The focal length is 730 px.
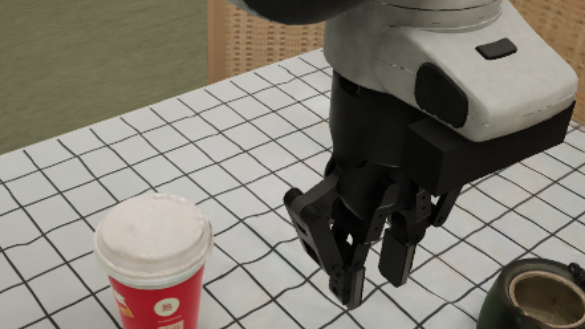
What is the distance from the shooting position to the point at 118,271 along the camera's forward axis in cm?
48.4

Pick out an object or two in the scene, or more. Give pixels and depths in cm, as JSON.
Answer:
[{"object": "green teapot", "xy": [536, 324], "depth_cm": 52.0}]

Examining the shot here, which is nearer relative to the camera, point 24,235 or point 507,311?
point 507,311

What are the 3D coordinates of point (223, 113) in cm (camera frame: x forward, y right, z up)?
(84.3, -8.0, 6.0)

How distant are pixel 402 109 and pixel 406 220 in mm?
114

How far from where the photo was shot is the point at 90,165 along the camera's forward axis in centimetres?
74.9

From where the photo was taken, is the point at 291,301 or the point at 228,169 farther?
the point at 228,169

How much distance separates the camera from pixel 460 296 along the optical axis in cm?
61.8

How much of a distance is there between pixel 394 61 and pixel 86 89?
2104 mm

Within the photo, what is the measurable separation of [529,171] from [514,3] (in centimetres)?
57.7

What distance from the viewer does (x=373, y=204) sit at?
416mm

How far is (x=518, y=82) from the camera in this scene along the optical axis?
319mm

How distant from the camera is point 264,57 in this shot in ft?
4.42

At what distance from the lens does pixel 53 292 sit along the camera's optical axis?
0.60 m

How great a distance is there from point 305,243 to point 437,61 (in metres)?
0.16

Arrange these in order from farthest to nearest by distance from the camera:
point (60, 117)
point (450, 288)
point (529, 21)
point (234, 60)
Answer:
point (60, 117) > point (234, 60) > point (529, 21) > point (450, 288)

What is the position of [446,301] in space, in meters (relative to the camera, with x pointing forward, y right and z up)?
(0.607, 0.128, -0.114)

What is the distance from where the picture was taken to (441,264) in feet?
2.12
